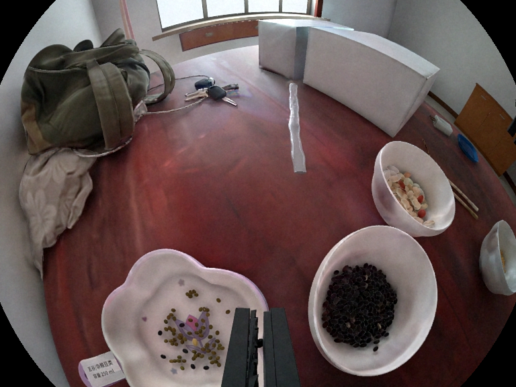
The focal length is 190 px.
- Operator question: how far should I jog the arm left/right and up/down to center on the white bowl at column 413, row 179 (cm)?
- Lining the jaws up with the white bowl at column 413, row 179 requires a translation of 21.5 cm right and 6.1 cm up.
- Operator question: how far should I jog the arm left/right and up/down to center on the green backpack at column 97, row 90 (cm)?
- Lining the jaws up with the green backpack at column 97, row 90 requires a translation of 22.2 cm left and 18.8 cm up.
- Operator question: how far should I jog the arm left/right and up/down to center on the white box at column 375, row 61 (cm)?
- Lining the jaws up with the white box at column 375, row 61 requires a translation of 18.9 cm right and 25.1 cm up.
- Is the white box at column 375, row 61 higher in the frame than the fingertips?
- Yes.
